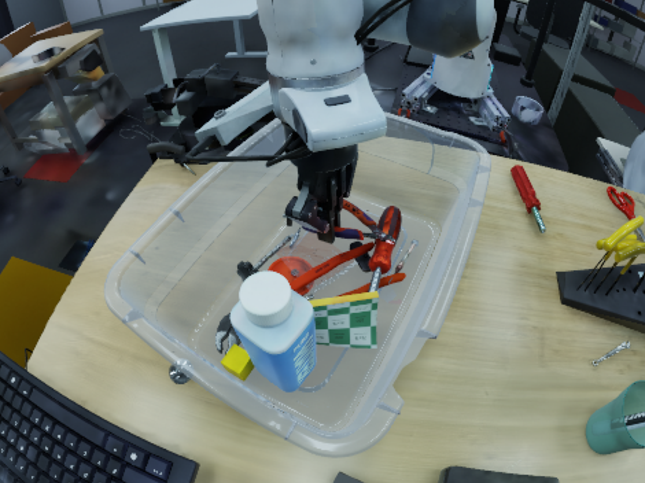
distance between the pliers @ [306, 280] and the thin rectangular block @ [350, 321] (millimetres)	85
pixel [227, 18] vs the blue bottle @ [275, 362] closest	blue bottle @ [275, 362]
pixel [468, 476] vs the pliers @ [306, 280] nearer camera	pixel [468, 476]
